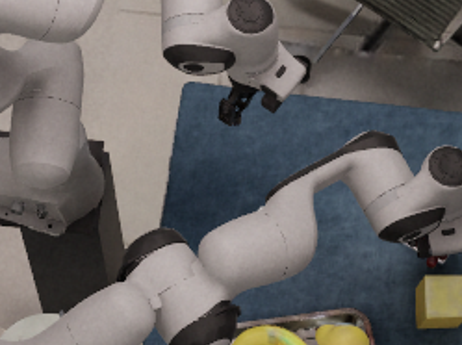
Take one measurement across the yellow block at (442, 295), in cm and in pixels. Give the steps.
Real size ≈ 8.6 cm
Edges: (442, 276), (442, 327)
Apparent size = 327 − 276 = 51 px
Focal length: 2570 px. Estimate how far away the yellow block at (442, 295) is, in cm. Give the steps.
Distance = focal length × real size ÷ apparent size = 2570 × 8.6 ÷ 51 = 433.4 cm
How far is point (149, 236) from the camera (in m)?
3.88
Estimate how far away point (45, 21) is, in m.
3.79
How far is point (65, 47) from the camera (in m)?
4.09
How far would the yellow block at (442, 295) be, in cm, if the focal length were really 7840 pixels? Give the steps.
Distance = focal length × real size ÷ apparent size = 7840 × 8.6 ÷ 51 = 1322.0 cm
